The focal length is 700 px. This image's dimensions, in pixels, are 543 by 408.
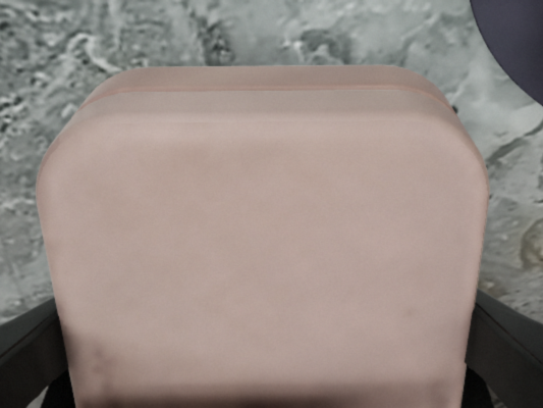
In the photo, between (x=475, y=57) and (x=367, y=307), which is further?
(x=475, y=57)

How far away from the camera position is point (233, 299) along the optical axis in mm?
108

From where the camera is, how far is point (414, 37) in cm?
15.0

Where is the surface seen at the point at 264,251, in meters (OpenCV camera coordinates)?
(-0.001, 0.007, 0.104)

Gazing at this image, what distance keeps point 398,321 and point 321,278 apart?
1.5cm

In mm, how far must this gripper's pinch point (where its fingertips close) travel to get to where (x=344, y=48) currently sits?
57

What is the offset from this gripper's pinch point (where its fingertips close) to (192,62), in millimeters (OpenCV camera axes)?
(-17, -51, 7)

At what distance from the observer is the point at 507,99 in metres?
0.155

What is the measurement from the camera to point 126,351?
11.3cm

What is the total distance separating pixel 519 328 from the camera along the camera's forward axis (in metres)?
0.102

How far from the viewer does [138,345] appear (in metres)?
0.113

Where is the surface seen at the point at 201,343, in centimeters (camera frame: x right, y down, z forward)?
(-1.1, 2.2, 11.2)

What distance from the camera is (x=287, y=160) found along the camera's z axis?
9.8 cm

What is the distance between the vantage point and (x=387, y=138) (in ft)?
0.316

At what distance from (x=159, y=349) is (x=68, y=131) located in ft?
0.124

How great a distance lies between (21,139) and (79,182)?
67 mm

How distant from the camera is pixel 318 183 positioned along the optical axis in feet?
0.325

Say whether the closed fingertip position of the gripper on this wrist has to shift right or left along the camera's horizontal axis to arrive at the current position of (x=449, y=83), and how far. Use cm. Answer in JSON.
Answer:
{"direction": "right", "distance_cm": 3.9}

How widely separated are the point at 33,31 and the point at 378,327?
0.313 feet

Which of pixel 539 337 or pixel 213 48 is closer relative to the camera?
pixel 539 337

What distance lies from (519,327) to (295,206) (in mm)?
38

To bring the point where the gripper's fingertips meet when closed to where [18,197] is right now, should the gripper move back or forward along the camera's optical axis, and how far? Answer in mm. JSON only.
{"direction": "forward", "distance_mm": 20}

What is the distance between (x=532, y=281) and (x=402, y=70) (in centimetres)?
8.4

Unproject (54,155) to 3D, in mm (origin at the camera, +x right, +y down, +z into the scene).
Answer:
(-31, -7, 100)
